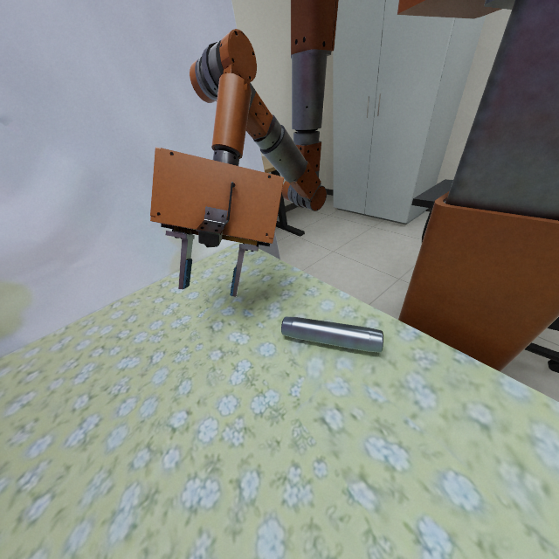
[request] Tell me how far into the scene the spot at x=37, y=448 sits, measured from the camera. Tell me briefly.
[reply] About 10.0 inches from the camera.
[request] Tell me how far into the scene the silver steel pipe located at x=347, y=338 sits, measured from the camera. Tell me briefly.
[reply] About 10.7 inches from the camera.
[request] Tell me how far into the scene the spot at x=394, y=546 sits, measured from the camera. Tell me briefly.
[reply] About 6.1 inches from the camera.
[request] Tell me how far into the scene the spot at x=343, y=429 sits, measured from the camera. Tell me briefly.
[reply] About 8.6 inches from the camera.
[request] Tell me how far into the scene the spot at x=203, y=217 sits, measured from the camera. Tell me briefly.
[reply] About 10.2 inches from the camera.
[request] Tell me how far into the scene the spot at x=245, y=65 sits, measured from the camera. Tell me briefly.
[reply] About 9.9 inches from the camera.
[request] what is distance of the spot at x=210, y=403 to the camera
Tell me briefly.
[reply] Estimated at 10.3 inches.
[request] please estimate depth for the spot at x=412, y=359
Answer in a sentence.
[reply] It's roughly 10.3 inches from the lens.
